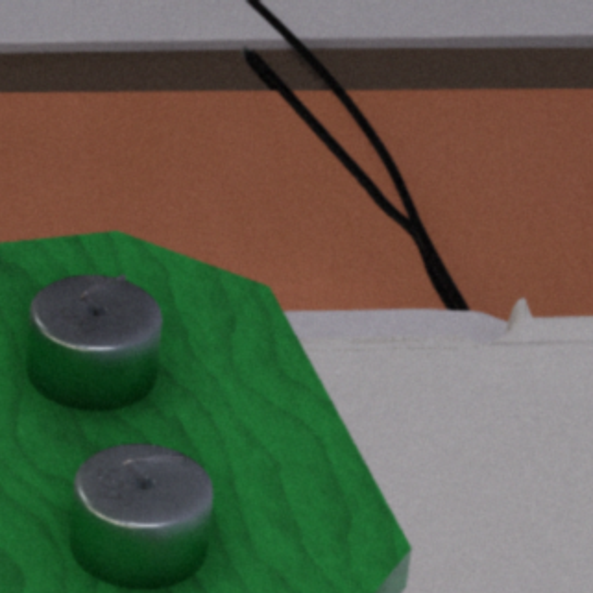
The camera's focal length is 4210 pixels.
the metal weight at [128, 529] camera depth - 28.9 inches
width of the metal weight at [128, 529] in scene - 1.0 inches
real distance the black cable at [375, 193] to the metal weight at [128, 529] - 31.5 inches
